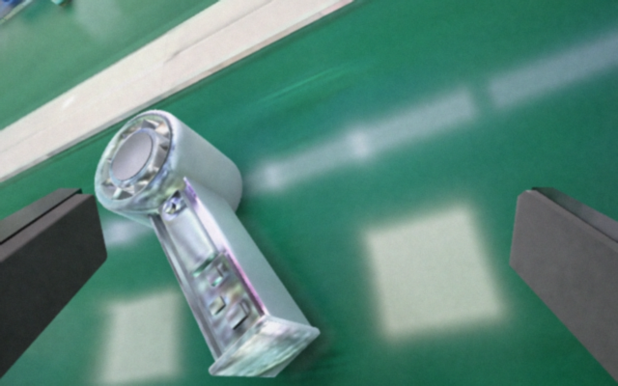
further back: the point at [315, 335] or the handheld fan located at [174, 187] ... handheld fan located at [174, 187]
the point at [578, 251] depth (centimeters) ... 5.9
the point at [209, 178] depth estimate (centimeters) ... 21.6
